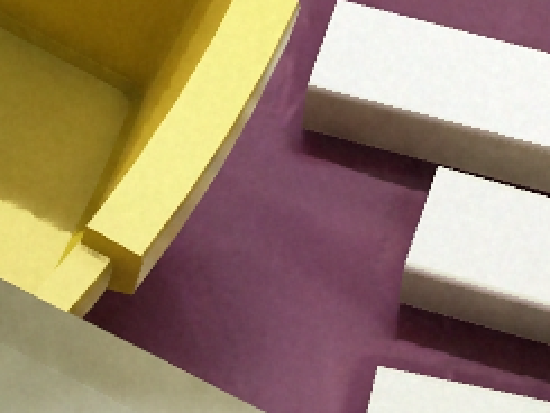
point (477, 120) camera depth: 1.3m.
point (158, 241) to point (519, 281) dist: 0.2m.
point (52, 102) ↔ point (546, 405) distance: 0.2m.
